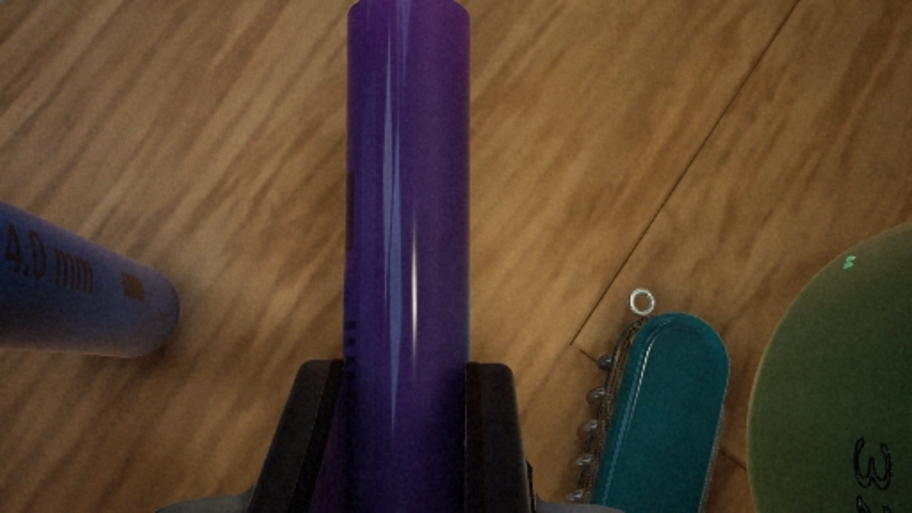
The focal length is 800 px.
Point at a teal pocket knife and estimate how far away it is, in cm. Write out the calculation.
Position in the image: (652, 403)
Edge pixels: (588, 392), (724, 422)
Apparent span = sqrt((724 - 588)**2 + (422 - 392)**2) = 139 px
Physical span ~ 2.7 cm
Distance from the camera = focal length * physical span / apparent span = 800 * 2.7 / 139 = 15.5 cm
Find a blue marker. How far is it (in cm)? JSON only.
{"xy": [116, 307], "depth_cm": 12.1}
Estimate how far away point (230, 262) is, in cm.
16.1
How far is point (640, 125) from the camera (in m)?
0.17
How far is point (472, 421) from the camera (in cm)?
9.2
